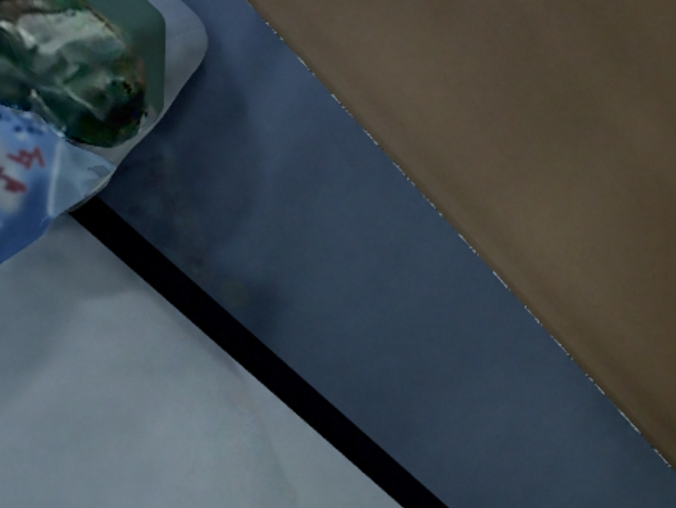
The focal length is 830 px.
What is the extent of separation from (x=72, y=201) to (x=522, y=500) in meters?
0.934

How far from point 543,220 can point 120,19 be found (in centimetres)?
86.4

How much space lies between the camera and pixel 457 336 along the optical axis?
133.6 centimetres

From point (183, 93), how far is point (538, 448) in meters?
0.813

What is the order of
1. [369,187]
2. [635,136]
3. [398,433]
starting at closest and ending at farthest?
[635,136], [369,187], [398,433]

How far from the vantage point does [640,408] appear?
0.630 ft

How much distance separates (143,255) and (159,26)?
43.0 cm

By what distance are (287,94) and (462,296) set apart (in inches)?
16.35

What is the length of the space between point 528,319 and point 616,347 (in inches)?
45.02

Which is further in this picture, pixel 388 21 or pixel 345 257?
pixel 345 257

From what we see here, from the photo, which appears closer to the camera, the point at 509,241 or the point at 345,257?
the point at 509,241

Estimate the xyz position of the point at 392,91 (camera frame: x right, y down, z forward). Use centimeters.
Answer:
(1.2, -3.5, 17.7)

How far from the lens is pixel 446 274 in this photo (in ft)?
4.276

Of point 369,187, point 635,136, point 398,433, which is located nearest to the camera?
point 635,136

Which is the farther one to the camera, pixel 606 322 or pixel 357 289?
pixel 357 289

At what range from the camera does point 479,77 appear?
6.82 inches

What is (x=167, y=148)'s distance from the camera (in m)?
1.315

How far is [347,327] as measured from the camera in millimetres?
1365

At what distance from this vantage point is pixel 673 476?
1352 mm

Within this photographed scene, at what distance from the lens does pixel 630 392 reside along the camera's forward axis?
191 millimetres

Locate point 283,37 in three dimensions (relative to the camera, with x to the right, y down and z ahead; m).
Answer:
(-0.012, -0.046, 0.178)

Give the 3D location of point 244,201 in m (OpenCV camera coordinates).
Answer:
(-0.150, -0.084, 1.322)

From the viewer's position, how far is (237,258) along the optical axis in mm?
1358
